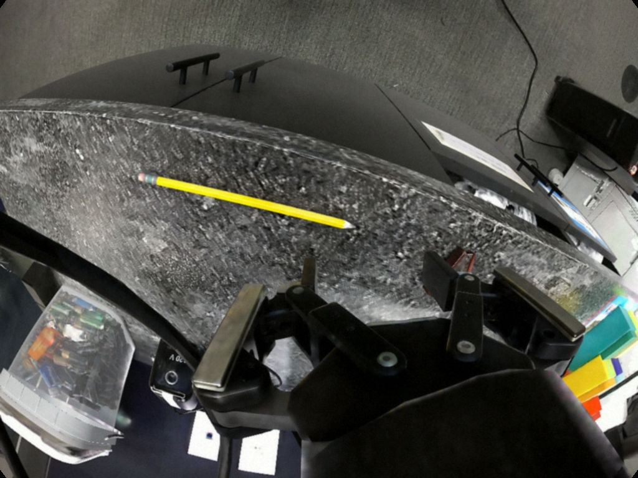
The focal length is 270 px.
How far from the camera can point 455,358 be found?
0.068 metres

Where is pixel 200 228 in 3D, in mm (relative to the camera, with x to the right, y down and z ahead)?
(-108, -9, 231)

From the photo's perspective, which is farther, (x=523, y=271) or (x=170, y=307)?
(x=170, y=307)

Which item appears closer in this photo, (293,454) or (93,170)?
(93,170)

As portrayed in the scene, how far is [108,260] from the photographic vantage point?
0.896 ft

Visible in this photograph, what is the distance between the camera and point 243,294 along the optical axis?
0.109 m

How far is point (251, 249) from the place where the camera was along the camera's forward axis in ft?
0.804

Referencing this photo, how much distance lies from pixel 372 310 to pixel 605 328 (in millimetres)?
591

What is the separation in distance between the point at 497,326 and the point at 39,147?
0.414m

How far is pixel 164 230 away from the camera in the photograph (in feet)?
0.769

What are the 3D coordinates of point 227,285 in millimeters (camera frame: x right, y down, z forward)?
(-101, 52, 285)

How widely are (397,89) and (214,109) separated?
2.843ft

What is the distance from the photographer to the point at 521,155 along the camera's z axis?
98.6cm

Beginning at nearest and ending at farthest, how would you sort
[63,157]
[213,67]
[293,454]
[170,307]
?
[63,157] < [170,307] < [213,67] < [293,454]

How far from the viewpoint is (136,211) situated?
22.0 cm

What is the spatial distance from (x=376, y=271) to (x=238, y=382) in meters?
0.204

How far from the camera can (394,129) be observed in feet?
1.190
